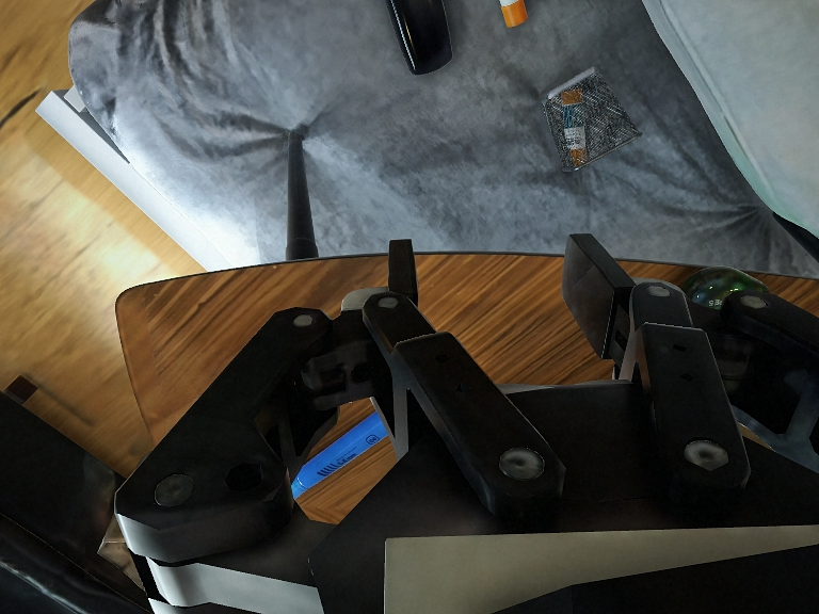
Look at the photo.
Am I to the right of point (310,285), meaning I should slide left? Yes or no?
yes
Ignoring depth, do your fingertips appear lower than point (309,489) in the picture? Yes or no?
no
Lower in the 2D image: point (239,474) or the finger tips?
point (239,474)
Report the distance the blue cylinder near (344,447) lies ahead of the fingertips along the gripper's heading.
126mm
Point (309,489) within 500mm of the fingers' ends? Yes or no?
yes
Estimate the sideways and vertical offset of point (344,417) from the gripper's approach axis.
63mm to the left, 182mm down
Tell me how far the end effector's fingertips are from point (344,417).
240mm
